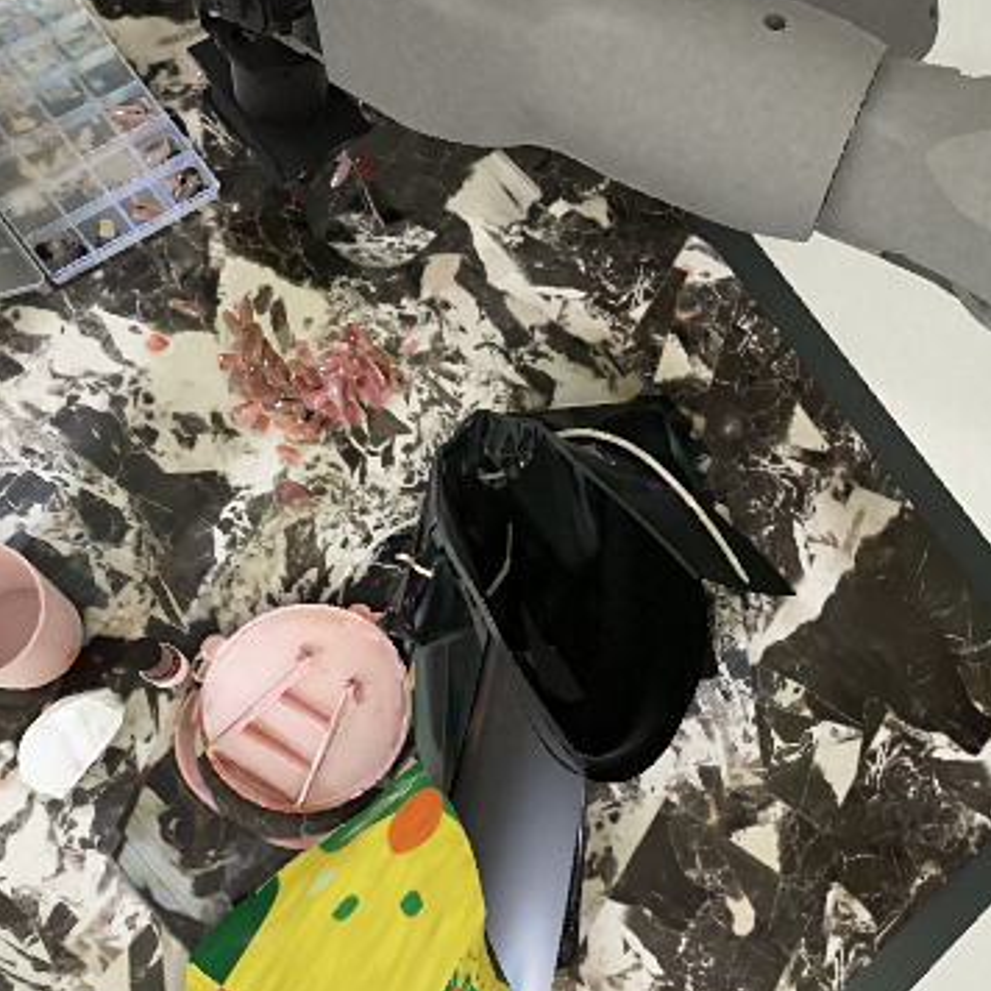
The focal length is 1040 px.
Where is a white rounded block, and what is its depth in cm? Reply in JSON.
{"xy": [65, 733], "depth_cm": 65.7}
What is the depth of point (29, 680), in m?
0.628
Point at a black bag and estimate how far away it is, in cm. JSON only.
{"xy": [552, 508], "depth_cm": 73.4}
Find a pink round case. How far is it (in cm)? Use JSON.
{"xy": [324, 730], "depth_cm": 70.4}
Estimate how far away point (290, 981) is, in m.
0.628
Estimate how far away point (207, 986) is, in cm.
62.7
